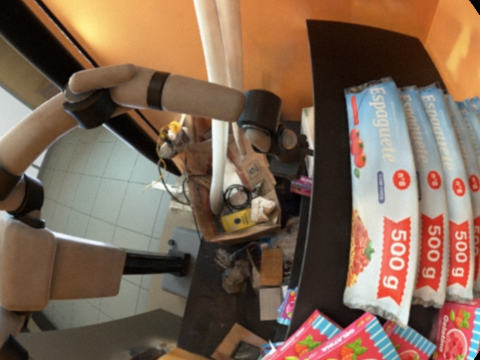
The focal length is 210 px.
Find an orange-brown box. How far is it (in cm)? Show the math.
Location: (271, 266)
Edge pixels: (252, 266), (283, 266)
Apparent size = 283 − 252 = 31 px
True size ≈ 12.8 cm
Distance from the camera = focal length × true size ÷ apparent size = 210 × 12.8 ÷ 31 = 86.7 cm
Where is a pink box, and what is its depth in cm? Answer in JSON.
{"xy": [364, 345], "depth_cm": 12.5}
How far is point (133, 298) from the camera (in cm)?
151.9
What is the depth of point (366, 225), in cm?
19.0
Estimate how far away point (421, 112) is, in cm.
18.3
